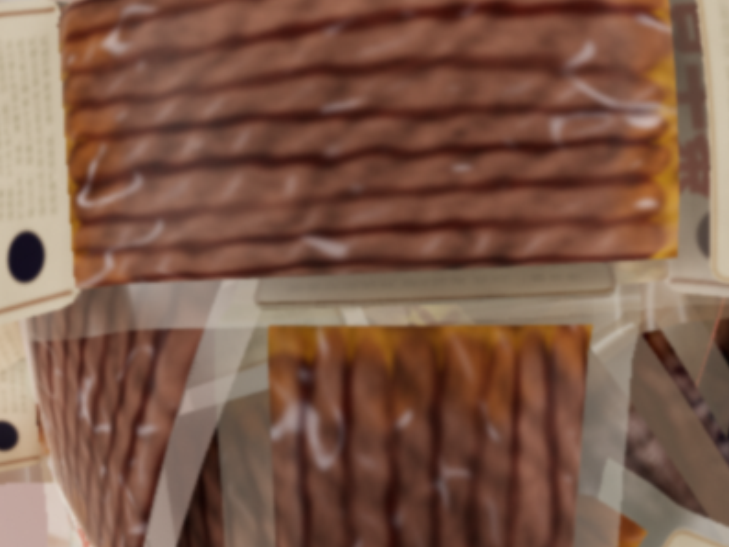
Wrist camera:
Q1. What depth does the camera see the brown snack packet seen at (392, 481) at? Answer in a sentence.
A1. It's about 9.1 centimeters away.

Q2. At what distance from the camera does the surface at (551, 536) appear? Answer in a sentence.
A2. It's about 9.2 centimeters away.

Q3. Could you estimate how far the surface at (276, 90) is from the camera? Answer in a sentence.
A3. I'd estimate 8.7 centimeters.

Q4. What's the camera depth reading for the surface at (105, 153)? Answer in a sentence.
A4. It's about 9.4 centimeters away.

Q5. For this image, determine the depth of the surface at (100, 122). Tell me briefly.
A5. Around 9.3 centimeters.

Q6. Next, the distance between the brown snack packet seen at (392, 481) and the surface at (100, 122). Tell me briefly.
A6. Roughly 7.8 centimeters in a straight line.

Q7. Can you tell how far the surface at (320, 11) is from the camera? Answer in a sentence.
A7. The surface at (320, 11) sits about 8.3 centimeters away.

